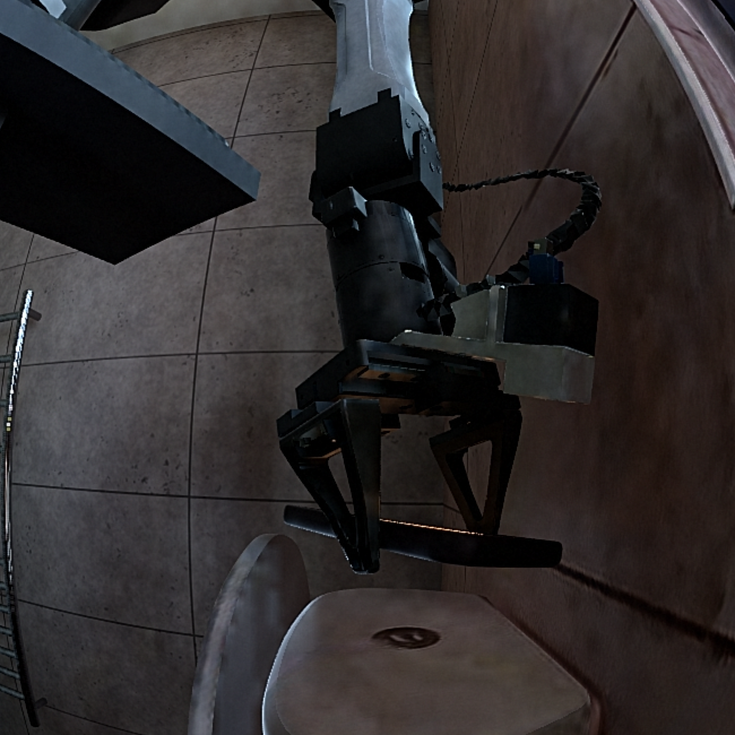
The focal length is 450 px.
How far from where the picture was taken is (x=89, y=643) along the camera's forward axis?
0.757 meters

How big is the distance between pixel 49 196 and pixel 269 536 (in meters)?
0.269

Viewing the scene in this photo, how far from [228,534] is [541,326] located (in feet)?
2.672

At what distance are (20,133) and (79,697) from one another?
4.002ft

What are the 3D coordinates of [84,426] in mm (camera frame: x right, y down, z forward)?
(-645, 110, 877)

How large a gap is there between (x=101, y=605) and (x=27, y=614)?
10.47 inches

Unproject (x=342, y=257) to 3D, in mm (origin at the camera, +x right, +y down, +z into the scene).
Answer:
(-15, -64, 255)

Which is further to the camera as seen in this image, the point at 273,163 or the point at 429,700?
the point at 273,163

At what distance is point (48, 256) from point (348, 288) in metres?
1.170

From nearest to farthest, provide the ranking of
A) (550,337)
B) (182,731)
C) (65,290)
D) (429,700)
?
(550,337)
(429,700)
(182,731)
(65,290)

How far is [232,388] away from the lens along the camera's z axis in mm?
886

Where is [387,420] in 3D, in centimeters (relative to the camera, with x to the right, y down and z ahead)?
(1.1, 2.9, 24.7)

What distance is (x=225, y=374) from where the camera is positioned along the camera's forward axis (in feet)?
2.931

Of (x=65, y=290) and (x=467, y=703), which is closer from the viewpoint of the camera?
(x=467, y=703)

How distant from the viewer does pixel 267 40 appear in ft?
3.786

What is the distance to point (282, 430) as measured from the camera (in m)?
0.219

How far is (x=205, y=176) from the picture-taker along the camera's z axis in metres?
0.127

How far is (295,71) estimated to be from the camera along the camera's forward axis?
1105 millimetres

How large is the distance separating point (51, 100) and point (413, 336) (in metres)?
0.169

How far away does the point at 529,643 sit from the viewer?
9.88 inches

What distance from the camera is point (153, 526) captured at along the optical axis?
2.699 feet

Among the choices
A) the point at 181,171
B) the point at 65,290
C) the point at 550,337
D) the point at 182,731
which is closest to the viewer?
the point at 181,171
